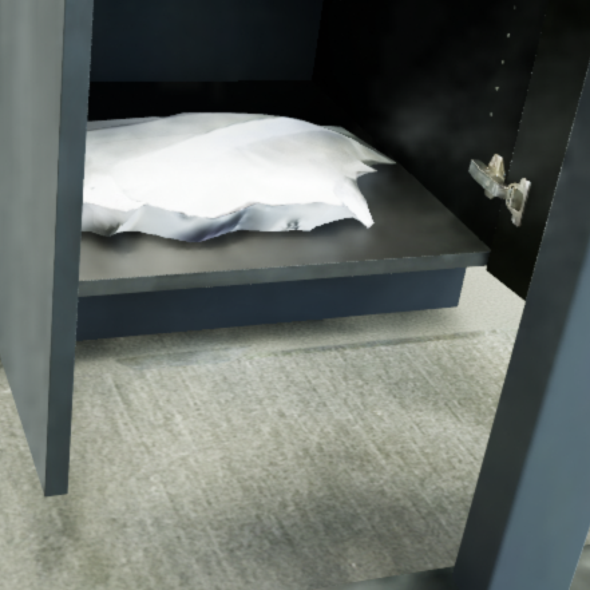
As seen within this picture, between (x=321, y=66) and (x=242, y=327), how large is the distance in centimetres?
56.8

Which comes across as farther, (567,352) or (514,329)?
(514,329)

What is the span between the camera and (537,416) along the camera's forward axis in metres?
0.886

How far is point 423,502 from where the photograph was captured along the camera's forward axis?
124.5 centimetres

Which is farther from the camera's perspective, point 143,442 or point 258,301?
point 258,301

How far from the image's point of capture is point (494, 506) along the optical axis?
3.111 feet

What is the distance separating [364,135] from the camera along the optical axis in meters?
1.764

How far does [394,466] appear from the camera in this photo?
1292 mm

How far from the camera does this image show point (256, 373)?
4.631 feet

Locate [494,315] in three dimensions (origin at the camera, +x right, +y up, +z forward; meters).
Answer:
(0.258, -0.026, 1.608)

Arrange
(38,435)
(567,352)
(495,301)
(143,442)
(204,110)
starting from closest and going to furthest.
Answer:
(567,352) → (38,435) → (143,442) → (495,301) → (204,110)

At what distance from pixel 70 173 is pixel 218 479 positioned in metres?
0.447

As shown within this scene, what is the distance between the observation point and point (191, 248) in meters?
1.394

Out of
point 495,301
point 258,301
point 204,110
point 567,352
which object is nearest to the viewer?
point 567,352

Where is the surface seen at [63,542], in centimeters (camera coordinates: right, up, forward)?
(-20.9, -22.3, 112.5)

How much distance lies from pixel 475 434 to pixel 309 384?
0.635 feet

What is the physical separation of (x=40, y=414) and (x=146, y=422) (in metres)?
0.296

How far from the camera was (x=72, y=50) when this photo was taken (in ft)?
2.768

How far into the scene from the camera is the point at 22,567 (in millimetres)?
1090

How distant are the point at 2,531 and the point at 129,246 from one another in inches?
14.75

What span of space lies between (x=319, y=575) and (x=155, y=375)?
350mm

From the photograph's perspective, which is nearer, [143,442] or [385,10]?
[143,442]

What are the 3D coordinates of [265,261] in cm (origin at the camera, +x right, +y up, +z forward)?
(-3.3, 3.7, 139.0)
